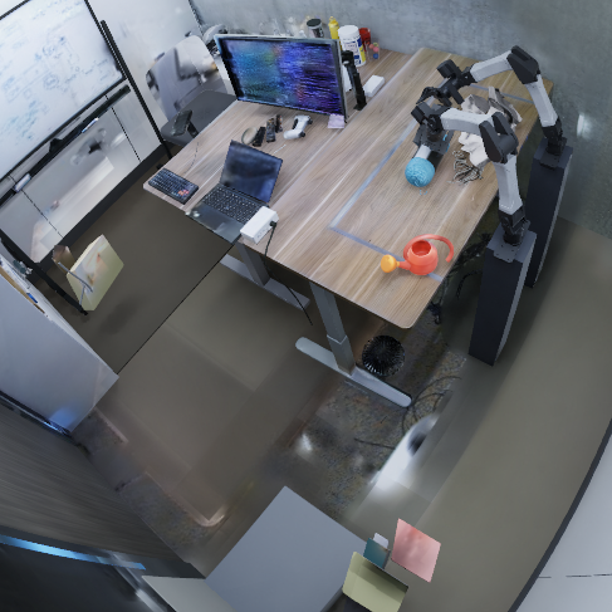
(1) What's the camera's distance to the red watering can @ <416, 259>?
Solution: 1.54 m
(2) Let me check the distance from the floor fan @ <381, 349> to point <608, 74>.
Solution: 1.67 m
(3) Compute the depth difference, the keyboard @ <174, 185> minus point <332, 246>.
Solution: 0.43 m
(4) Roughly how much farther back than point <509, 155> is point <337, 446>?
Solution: 0.90 m
